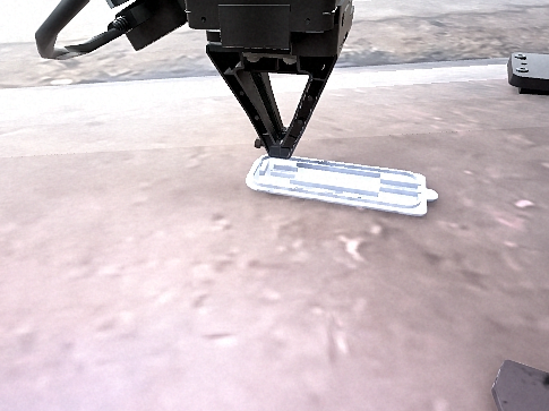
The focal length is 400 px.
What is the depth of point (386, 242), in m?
0.218
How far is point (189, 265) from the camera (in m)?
0.214
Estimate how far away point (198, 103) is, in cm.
40.4
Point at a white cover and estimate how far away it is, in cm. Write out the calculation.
Location: (281, 181)
Endpoints: (251, 168), (437, 197)
Size in pixels = √((437 − 251)² + (197 − 168)²) = 188 px
Actual size ≈ 11.8 cm
Depth = focal length × actual size / size in pixels = 400 × 11.8 / 188 = 25.1 cm
